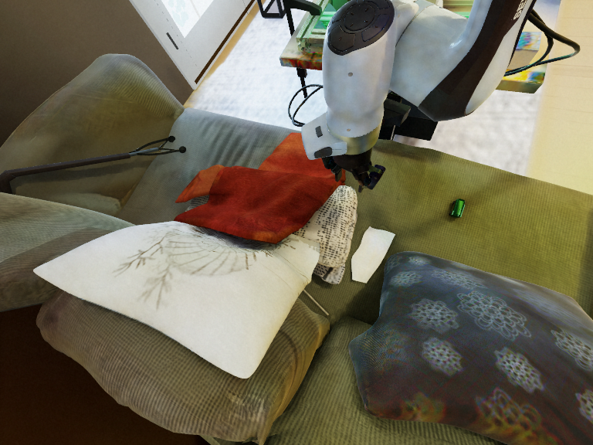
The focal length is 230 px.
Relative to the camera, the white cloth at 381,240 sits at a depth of 0.718 meters.
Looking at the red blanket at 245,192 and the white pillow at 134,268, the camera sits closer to the white pillow.
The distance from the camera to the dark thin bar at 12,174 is 0.703 meters.
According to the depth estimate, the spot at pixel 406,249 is 0.705 meters from the camera.
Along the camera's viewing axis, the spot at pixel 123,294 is 0.347 meters out.
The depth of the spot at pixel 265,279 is 0.413 meters.
